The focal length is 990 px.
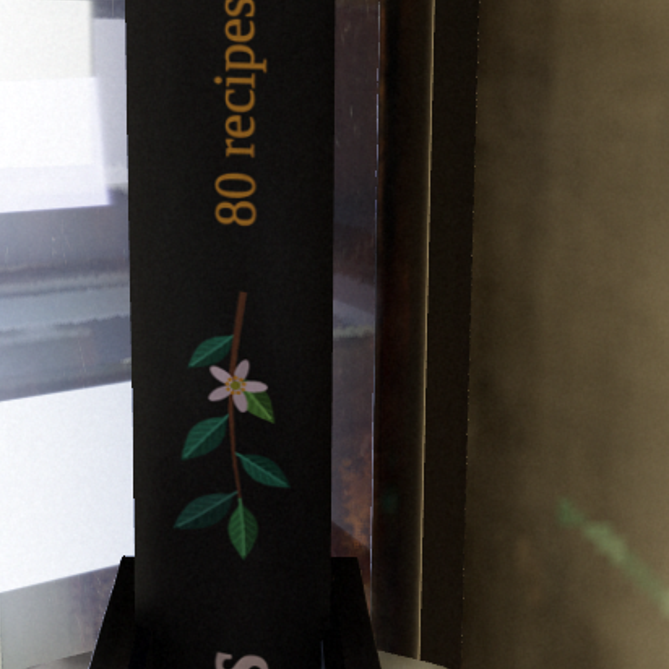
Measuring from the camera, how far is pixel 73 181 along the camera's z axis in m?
0.509

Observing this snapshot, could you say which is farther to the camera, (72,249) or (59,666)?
(72,249)

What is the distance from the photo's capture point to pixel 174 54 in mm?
120

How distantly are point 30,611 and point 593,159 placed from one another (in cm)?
50.0

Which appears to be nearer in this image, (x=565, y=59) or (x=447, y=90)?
(x=447, y=90)

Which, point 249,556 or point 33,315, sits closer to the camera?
point 249,556

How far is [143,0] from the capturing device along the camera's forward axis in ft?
0.392

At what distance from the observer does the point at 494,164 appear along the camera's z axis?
0.414 meters

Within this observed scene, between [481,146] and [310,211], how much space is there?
0.308 metres

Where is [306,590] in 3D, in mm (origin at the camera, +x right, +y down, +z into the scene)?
(-4, 34, 135)

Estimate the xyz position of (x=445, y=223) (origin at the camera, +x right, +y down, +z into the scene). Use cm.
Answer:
(3.5, -3.5, 31.2)

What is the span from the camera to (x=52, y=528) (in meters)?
0.610

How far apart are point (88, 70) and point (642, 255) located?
0.907 ft

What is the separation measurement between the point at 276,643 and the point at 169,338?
0.142 feet

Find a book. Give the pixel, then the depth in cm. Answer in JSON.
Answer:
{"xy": [246, 5], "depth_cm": 11.9}

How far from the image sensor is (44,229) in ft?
1.846

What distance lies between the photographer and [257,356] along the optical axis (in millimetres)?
127

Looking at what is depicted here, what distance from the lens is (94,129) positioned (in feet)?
1.555
